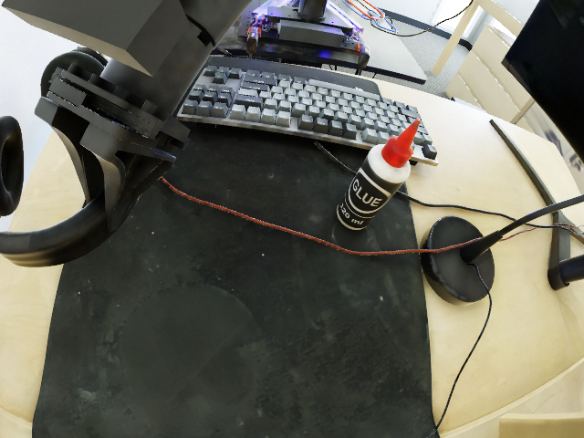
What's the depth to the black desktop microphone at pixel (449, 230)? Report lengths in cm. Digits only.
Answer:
32.0
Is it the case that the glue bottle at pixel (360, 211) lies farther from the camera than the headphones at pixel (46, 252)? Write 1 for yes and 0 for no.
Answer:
1
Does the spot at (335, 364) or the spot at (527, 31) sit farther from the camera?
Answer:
spot at (527, 31)
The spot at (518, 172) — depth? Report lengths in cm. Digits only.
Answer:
46.0
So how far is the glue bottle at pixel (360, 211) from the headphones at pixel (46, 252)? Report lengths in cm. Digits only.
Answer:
28.2
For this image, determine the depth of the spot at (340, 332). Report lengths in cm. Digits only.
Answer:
25.8
